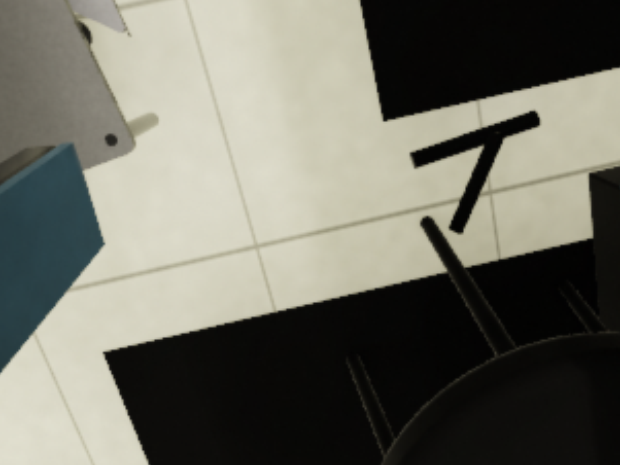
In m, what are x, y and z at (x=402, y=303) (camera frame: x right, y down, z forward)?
(0.167, 0.124, 0.944)

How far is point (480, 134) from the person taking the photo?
823mm

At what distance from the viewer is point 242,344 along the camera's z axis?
0.965 m

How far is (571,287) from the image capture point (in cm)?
90.8

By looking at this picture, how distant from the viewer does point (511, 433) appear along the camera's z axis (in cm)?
46.7

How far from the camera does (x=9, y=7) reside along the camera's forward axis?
1.688ft

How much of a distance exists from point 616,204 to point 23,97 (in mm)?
799

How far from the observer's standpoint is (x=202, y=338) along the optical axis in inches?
37.79

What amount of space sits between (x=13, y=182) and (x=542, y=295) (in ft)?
3.238

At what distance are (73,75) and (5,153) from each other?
10.7 cm

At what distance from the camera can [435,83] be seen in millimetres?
820

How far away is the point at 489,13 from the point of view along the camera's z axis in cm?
78.6

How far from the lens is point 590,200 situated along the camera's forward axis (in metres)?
0.885

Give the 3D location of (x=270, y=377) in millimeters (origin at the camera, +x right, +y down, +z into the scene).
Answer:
(-65, 259, 989)

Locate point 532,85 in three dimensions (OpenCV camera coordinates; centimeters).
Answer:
(35.4, -23.3, 82.2)

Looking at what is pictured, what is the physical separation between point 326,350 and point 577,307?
1.411 feet
